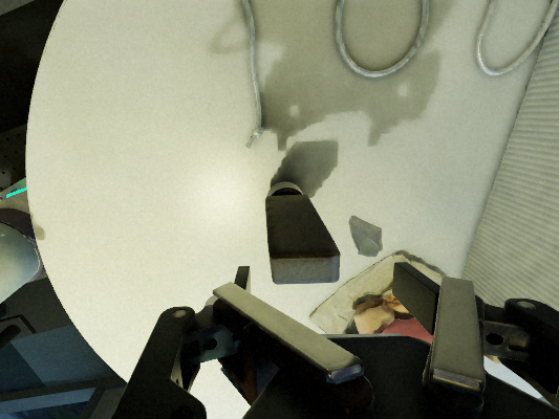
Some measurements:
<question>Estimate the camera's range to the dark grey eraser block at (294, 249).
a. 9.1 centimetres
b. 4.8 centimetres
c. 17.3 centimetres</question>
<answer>c. 17.3 centimetres</answer>
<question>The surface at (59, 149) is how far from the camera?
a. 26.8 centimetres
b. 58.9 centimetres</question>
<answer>a. 26.8 centimetres</answer>
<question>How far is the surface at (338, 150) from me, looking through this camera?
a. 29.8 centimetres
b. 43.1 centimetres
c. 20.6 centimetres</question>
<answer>a. 29.8 centimetres</answer>
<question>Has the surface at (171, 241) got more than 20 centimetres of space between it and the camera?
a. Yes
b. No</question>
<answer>a. Yes</answer>
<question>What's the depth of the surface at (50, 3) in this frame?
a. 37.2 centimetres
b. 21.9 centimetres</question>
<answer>a. 37.2 centimetres</answer>
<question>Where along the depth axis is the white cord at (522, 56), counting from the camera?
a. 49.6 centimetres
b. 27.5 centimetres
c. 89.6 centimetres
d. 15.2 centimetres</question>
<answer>b. 27.5 centimetres</answer>
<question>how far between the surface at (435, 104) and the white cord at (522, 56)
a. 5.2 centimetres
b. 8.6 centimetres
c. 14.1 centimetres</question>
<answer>b. 8.6 centimetres</answer>
